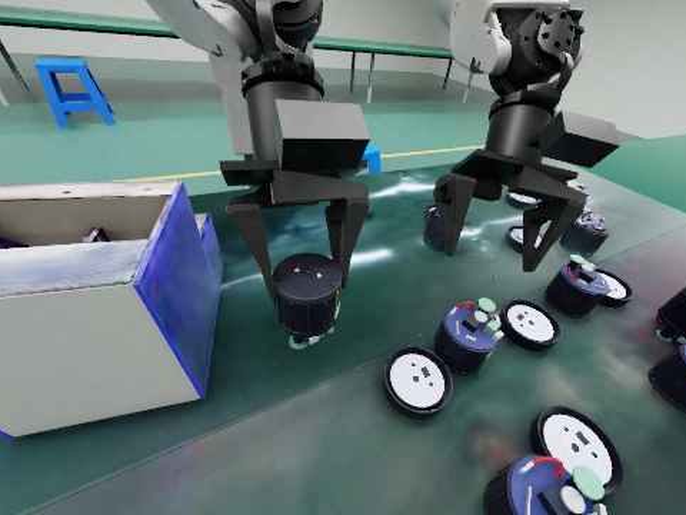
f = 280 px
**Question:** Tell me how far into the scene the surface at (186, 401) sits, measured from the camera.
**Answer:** 26.1 cm

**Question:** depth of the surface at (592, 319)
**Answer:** 35.6 cm

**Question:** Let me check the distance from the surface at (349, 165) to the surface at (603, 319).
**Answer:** 42.4 cm

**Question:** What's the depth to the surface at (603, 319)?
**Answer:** 35.6 cm

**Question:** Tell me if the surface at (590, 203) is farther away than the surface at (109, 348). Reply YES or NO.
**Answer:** YES

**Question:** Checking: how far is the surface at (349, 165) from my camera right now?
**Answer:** 15.7 cm

